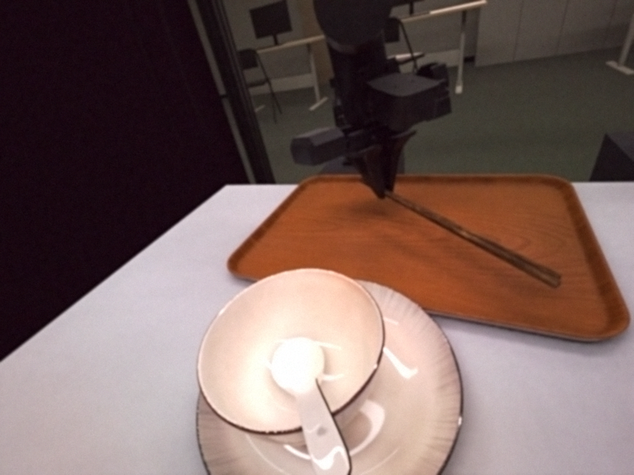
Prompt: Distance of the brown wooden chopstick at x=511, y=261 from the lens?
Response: 24.4 cm

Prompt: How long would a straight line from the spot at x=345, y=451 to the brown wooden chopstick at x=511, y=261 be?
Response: 20.3 cm

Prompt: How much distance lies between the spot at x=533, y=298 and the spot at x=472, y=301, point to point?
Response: 4.8 cm

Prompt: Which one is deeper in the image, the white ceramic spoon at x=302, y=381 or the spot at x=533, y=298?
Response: The spot at x=533, y=298

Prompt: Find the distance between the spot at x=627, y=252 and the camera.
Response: 28.1 cm

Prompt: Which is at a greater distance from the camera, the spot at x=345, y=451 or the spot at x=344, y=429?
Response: The spot at x=344, y=429

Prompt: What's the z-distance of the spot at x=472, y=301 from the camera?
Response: 26.6 cm

